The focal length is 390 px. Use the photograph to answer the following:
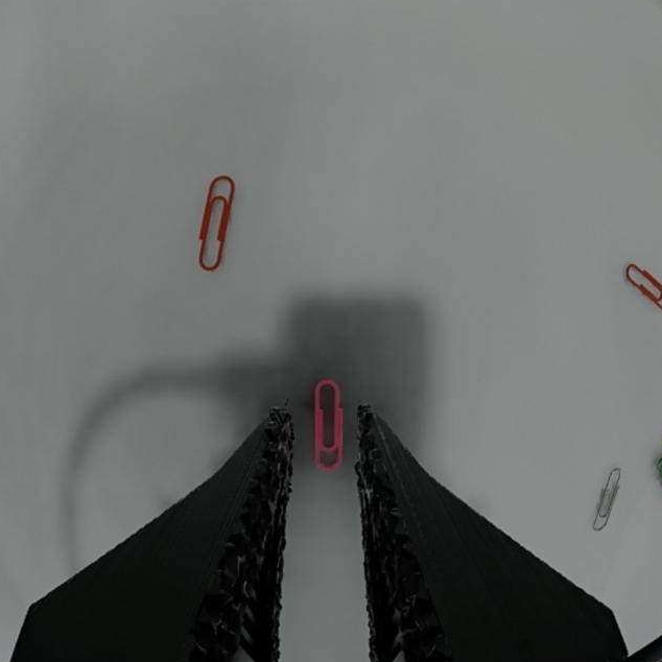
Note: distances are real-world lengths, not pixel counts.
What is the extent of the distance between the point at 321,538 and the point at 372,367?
6.0 centimetres

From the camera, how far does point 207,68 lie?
0.332 feet

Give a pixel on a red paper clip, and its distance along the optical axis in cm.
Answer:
[209, 207], 10.4 cm

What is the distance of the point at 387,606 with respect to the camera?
6.9cm

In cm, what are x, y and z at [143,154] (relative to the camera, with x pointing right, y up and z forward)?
(-5.9, 5.5, 10.4)

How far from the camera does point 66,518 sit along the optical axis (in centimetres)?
11.7

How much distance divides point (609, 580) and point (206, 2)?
11.26 inches

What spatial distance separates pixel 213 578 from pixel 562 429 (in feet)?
0.384

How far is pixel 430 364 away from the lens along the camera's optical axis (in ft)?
0.361

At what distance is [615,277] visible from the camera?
0.107 meters

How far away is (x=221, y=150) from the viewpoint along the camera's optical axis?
0.104 meters

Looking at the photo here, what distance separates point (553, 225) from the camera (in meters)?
0.106

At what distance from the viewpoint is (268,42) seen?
100mm

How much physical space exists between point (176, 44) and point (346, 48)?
58 mm

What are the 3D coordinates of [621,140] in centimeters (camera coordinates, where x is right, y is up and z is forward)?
(10.6, 6.8, 10.2)

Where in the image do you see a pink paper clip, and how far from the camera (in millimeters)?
[339,434], 110 millimeters

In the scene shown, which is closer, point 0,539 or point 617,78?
point 617,78
